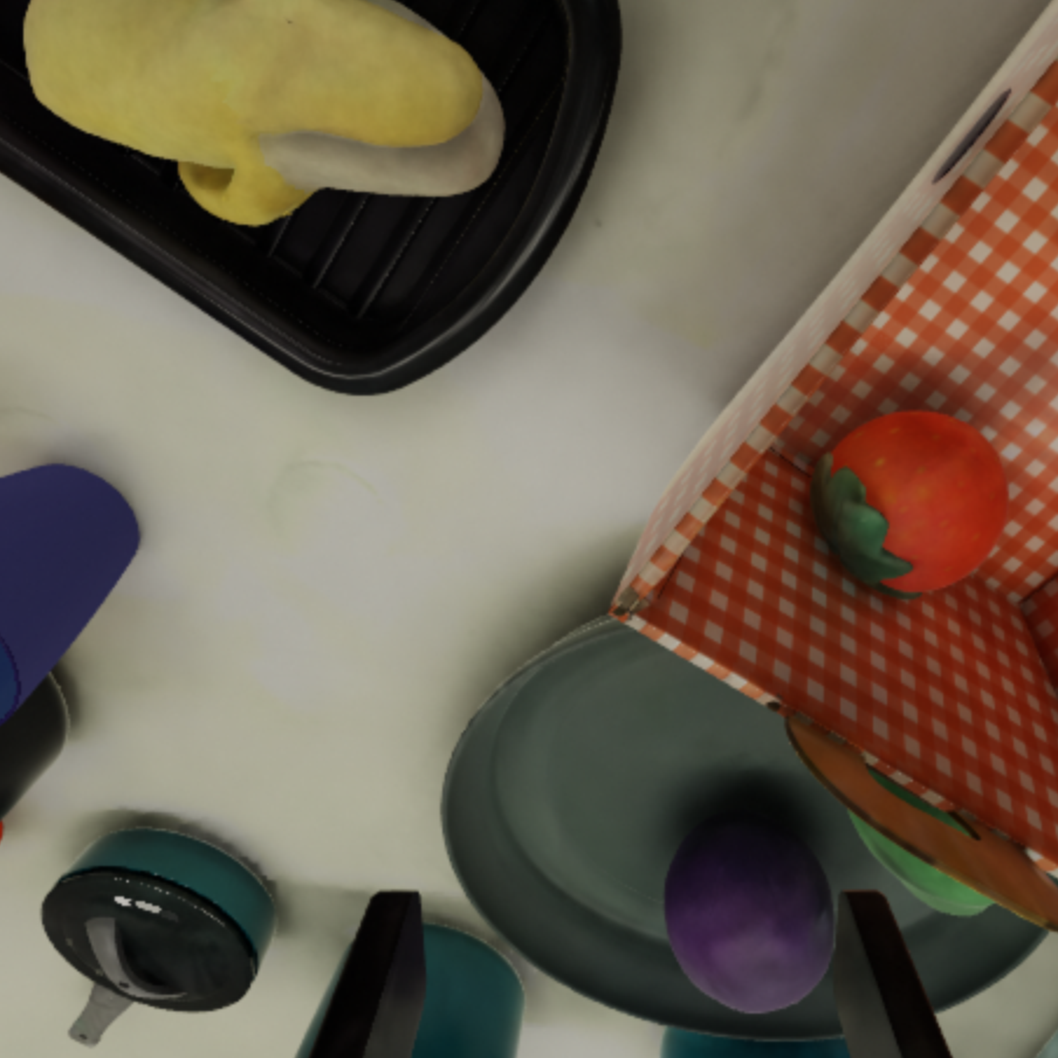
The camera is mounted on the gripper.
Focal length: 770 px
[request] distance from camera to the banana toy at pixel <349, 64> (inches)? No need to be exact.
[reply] about 7 in
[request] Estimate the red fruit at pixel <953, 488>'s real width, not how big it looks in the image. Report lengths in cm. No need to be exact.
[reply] about 5 cm
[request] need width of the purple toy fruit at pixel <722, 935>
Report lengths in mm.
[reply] about 66 mm
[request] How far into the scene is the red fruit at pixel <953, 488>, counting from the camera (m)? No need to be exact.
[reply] about 0.21 m
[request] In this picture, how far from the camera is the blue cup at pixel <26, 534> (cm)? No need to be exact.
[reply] about 26 cm
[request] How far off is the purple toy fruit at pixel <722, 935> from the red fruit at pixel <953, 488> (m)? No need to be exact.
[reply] about 0.20 m
